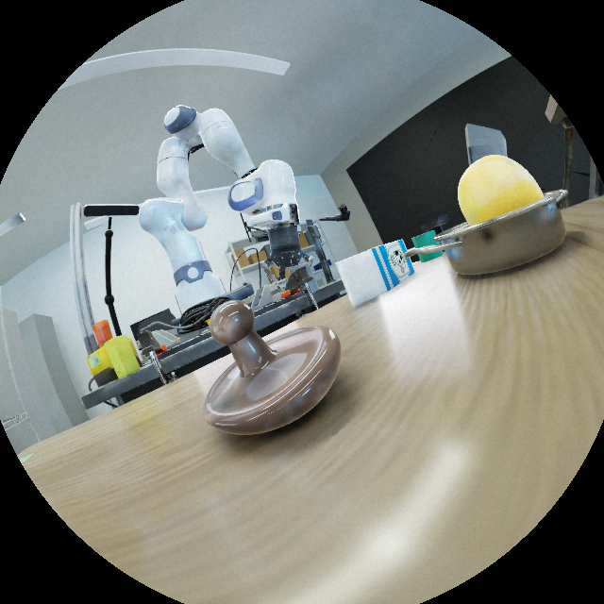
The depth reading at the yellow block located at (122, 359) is 24 cm.
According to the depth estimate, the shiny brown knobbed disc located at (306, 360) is 5 cm from the camera.
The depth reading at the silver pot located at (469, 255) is 9 cm.
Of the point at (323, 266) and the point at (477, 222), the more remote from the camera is the point at (323, 266).
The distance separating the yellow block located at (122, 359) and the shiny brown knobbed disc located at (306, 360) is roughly 33 cm.
